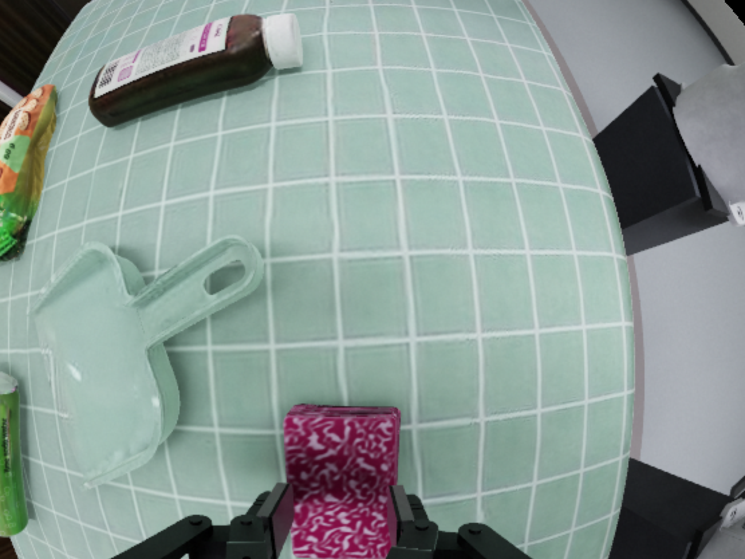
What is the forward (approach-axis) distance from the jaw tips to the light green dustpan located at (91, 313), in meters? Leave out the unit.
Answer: 0.030
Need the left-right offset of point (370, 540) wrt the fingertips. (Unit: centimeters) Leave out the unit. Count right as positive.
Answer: 1.5
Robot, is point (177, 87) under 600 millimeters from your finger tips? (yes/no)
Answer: yes
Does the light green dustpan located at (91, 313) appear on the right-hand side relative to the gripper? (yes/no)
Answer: no
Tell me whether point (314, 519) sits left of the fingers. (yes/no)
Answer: yes
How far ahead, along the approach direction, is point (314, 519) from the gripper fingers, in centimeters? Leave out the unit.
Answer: 1.8
